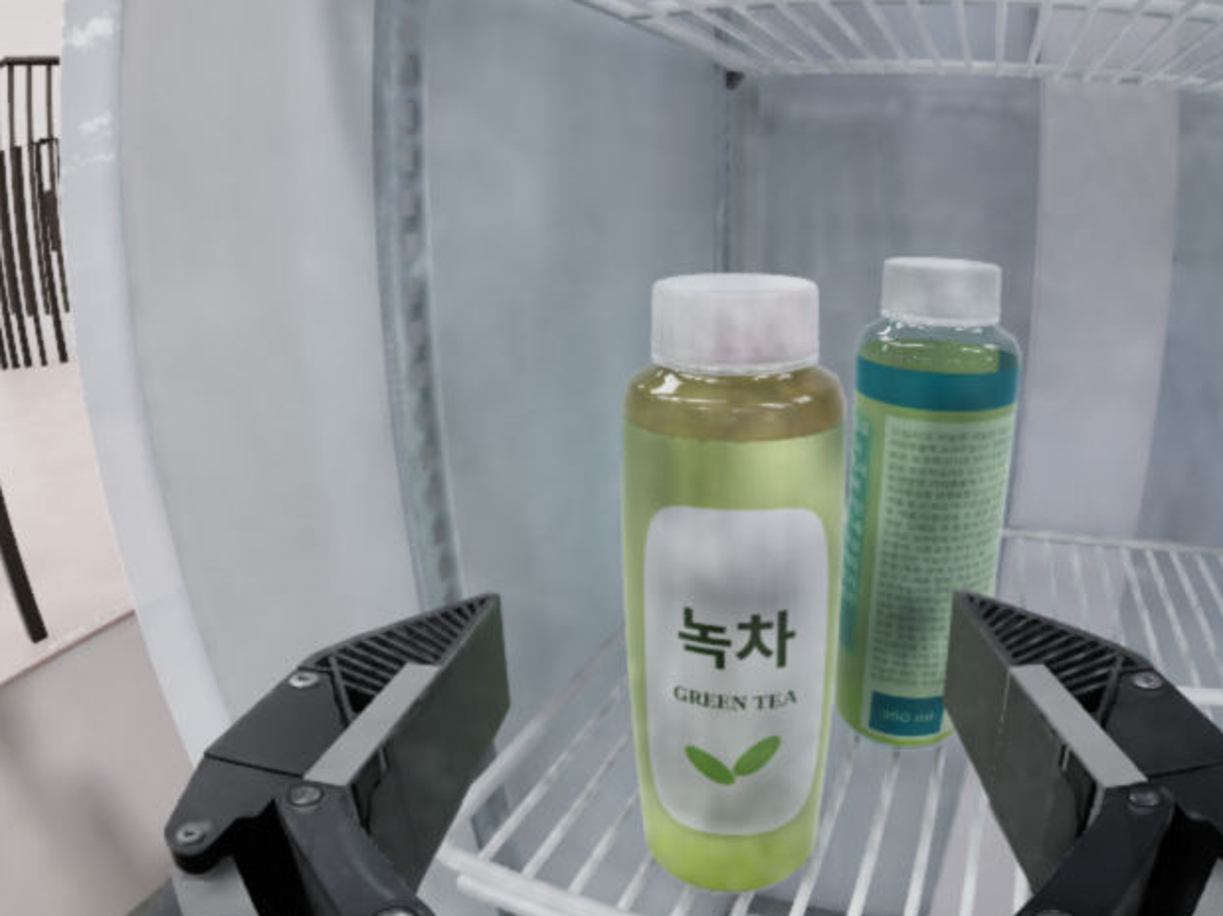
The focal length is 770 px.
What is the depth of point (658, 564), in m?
0.18
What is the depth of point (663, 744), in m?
0.19
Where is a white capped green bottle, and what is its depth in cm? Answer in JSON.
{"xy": [727, 469], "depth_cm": 16.5}
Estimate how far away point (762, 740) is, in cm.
18.4
